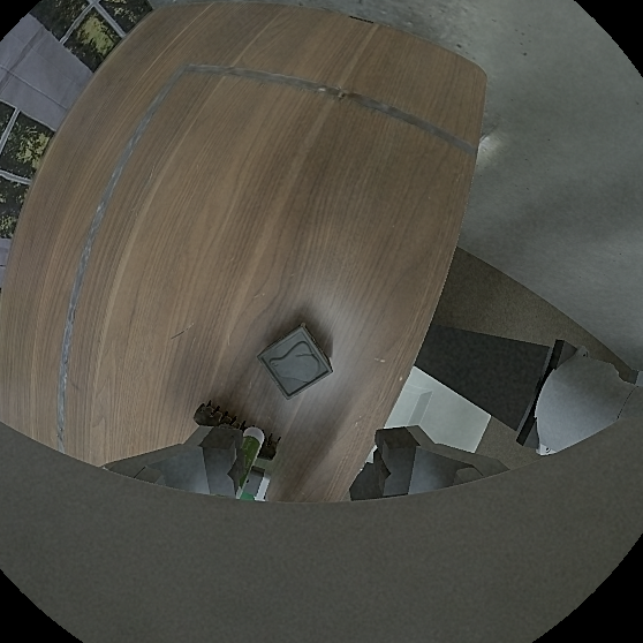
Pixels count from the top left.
(1) Between the spot at pixel (269, 388) and the dark gray block near (300, 372), what's closest to the camera?
1) the spot at pixel (269, 388) 2) the dark gray block near (300, 372)
Solution: 2
(2) Between the spot at pixel (575, 300) and the spot at pixel (125, 400), what's closest to the camera?
1) the spot at pixel (575, 300) 2) the spot at pixel (125, 400)
Solution: 2
(3) Between the spot at pixel (476, 327) and the spot at pixel (244, 178), what's closest to the camera?
1) the spot at pixel (476, 327) 2) the spot at pixel (244, 178)
Solution: 2
(4) Give me the depth of the spot at pixel (275, 348).
1) 52cm 2) 26cm
Solution: 2
(5) Determine the distance from the dark gray block near (300, 372) to the spot at pixel (111, 221).
1) 9cm 2) 17cm 3) 33cm 4) 5cm
Solution: 3
